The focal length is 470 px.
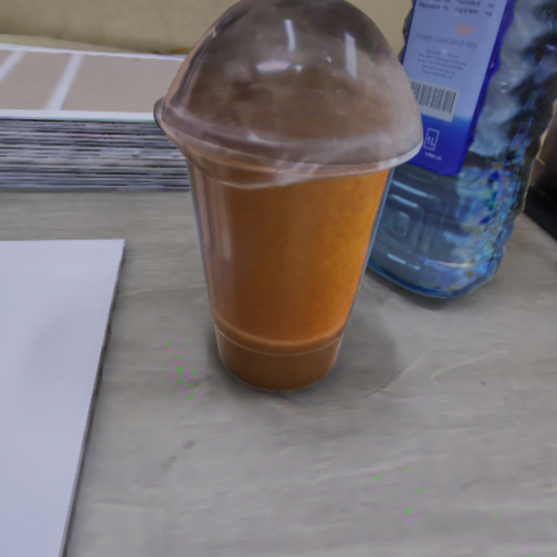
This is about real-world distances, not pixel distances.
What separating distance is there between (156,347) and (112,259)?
0.238 ft

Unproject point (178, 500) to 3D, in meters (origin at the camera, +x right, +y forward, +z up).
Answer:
(-0.034, 0.166, -0.077)

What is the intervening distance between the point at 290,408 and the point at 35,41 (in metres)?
0.473

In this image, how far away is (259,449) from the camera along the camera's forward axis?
184 mm

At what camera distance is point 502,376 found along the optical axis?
0.734 ft

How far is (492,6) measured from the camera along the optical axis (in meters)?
0.188

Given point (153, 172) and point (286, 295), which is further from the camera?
point (153, 172)

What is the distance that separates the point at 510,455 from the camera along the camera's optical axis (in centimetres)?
18.8

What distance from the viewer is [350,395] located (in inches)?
8.20

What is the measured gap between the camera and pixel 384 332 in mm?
244

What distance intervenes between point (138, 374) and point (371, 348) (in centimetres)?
11.1

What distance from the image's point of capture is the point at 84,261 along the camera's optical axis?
266 mm

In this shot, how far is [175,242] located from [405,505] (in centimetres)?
20.1

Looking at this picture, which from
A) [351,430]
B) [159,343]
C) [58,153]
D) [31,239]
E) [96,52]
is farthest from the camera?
[96,52]

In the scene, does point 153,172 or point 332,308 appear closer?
point 332,308

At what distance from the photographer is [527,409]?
0.683 ft

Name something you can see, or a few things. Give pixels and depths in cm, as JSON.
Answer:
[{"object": "clear domed cup lid", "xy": [224, 113], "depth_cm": 12.6}, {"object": "stacked sheets", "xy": [101, 151], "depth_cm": 33.3}]

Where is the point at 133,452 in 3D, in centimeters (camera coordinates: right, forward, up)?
(-5.4, 17.9, -6.5)
